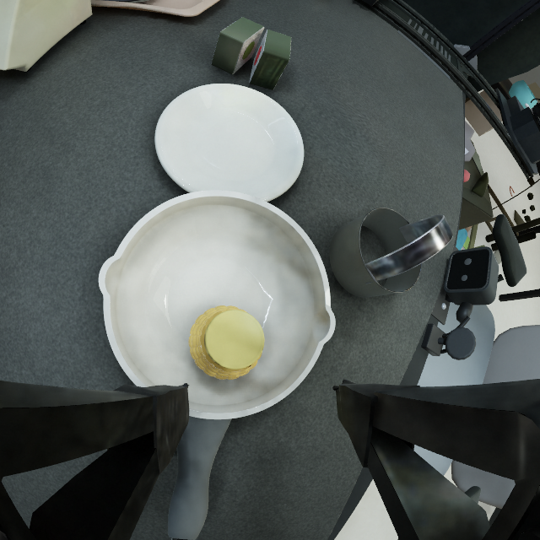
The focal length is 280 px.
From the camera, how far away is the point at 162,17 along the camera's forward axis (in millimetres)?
178

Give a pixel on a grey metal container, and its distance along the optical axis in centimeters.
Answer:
[348,266], 16.8 centimeters

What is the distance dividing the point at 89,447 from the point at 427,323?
0.804 ft

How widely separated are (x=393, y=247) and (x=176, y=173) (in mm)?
160

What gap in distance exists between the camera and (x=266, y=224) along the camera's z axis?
152 mm

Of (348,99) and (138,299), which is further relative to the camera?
(348,99)

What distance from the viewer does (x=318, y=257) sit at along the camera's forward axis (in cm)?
14.4

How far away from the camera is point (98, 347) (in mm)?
130

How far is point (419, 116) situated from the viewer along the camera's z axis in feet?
0.88

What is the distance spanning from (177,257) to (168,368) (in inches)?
2.34

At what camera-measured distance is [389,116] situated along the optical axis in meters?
0.24

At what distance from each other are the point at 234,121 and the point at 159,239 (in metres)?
0.10

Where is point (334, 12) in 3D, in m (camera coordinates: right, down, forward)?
(0.091, -0.365, 0.269)

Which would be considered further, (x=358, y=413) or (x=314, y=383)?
(x=314, y=383)

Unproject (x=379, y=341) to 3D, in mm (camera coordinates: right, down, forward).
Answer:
(80, 52, 191)

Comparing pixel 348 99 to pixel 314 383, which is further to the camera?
pixel 348 99

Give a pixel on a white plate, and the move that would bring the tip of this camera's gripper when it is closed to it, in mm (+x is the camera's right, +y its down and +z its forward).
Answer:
(207, 157), offset (-37, -116, 76)

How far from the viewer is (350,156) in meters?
0.21

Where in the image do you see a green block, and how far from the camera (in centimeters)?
(270, 62), 16.8 centimeters

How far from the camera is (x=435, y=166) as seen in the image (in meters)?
0.26
